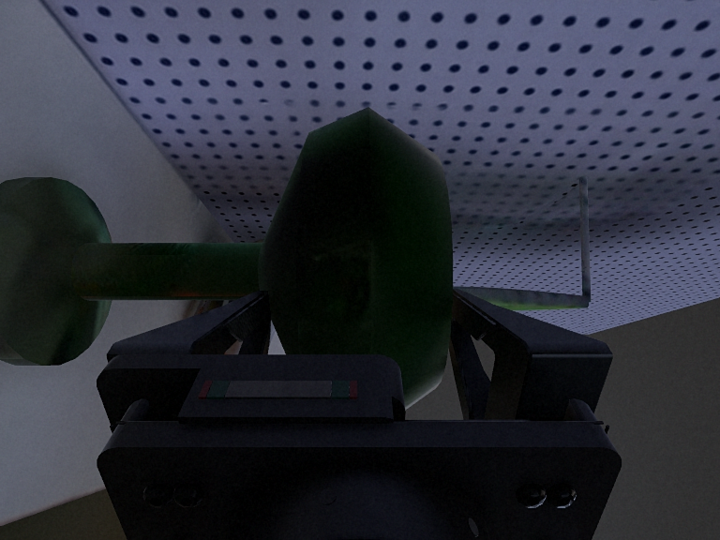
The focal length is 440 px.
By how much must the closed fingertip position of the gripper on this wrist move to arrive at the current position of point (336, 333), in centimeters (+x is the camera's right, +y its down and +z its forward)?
(-0.8, 0.5, -4.0)

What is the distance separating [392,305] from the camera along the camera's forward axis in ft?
0.47

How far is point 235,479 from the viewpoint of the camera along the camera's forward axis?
0.09 m

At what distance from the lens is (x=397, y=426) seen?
0.286ft

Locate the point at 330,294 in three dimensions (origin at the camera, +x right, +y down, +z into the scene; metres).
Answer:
(-0.010, 0.008, 0.144)

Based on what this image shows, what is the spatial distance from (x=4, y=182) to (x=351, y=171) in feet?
0.52

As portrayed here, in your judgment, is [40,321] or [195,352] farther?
[40,321]

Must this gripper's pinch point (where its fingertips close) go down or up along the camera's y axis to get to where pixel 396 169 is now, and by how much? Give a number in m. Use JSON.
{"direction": "up", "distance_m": 0.051}

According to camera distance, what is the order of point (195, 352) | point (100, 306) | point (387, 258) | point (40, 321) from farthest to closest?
point (100, 306), point (40, 321), point (387, 258), point (195, 352)

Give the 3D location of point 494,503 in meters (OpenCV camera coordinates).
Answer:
(0.028, 0.048, 0.091)

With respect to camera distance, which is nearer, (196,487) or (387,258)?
(196,487)

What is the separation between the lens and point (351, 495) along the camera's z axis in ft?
0.26

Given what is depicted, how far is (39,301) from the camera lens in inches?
7.41

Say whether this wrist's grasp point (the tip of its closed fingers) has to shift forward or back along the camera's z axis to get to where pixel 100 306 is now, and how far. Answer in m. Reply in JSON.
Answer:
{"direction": "forward", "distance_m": 0.043}

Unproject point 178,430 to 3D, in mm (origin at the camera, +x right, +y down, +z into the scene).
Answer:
(-36, 32, 86)

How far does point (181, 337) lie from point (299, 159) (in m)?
0.09

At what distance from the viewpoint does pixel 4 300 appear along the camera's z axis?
176mm

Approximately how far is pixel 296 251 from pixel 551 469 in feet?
0.32

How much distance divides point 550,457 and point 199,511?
7.2cm

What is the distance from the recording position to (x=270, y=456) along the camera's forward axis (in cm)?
8.4

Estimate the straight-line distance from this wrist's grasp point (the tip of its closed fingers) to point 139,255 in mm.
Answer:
105

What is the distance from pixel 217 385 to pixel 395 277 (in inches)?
2.71

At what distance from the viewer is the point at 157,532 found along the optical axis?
9.5 cm

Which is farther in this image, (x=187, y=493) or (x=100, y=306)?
(x=100, y=306)

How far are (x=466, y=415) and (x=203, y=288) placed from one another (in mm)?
126

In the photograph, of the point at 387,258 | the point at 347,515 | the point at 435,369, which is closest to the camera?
the point at 347,515

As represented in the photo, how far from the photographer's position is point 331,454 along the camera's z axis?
8.4 centimetres
